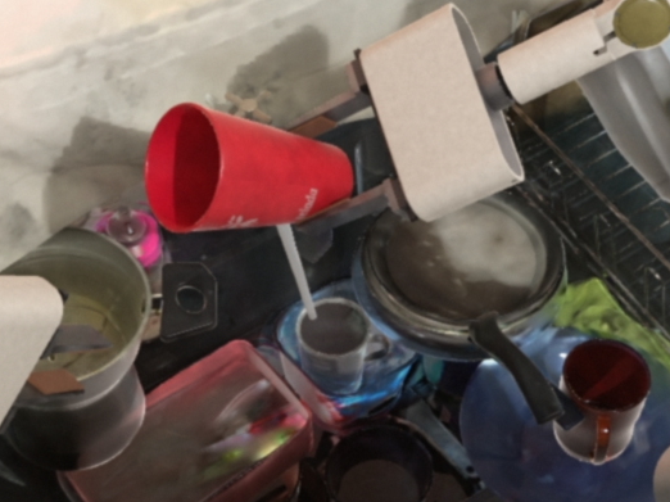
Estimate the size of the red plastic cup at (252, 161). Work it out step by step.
True size: about 15.5 cm
Endpoints: (143, 171), (345, 154)
Size in the image = sqrt((345 - 143)^2 + (171 - 154)^2) = 203 px
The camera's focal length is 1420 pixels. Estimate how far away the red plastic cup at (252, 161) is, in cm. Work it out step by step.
Depth = focal length * true size / size in the image = 1420 * 15.5 / 203 = 108.4 cm
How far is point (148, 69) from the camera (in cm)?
127.4
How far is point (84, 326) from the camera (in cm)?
110.0
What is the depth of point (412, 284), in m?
1.463
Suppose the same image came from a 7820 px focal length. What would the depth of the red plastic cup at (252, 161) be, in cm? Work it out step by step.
Depth = focal length * true size / size in the image = 7820 * 15.5 / 203 = 597.1 cm
